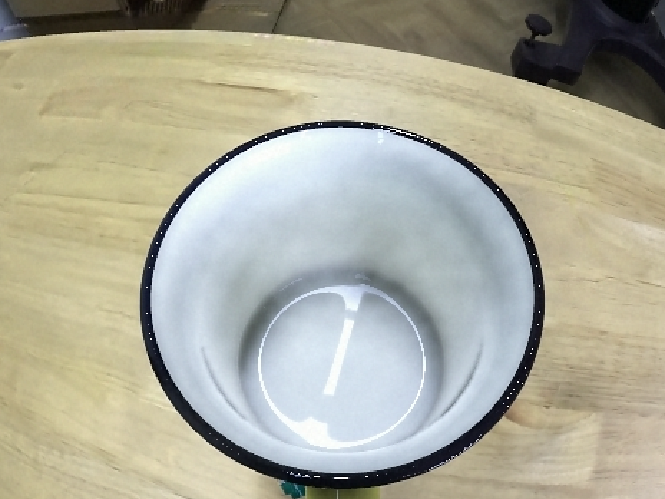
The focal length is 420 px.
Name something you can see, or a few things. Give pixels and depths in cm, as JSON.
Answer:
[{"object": "mug", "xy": [265, 340], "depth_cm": 16.3}]

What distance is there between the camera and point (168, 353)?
0.09m

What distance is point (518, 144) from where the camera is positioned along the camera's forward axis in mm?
305

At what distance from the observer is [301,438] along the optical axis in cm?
14.3

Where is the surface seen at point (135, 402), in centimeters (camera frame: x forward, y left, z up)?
(23.8, 12.6, -9.6)

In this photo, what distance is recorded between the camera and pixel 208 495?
217mm

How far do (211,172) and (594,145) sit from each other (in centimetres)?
33.0

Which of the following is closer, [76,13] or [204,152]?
[204,152]

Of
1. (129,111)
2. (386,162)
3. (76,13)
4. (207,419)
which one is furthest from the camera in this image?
(76,13)

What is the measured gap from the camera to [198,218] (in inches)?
4.28

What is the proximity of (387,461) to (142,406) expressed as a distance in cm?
21.7

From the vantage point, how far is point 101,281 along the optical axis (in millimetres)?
268

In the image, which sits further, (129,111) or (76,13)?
(76,13)

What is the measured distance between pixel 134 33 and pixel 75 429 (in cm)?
36.8

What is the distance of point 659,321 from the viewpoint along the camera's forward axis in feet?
0.82

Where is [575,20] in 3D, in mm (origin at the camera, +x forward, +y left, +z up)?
(1037, -752, 719)

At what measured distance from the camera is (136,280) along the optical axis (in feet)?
0.88

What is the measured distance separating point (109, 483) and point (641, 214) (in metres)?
0.44
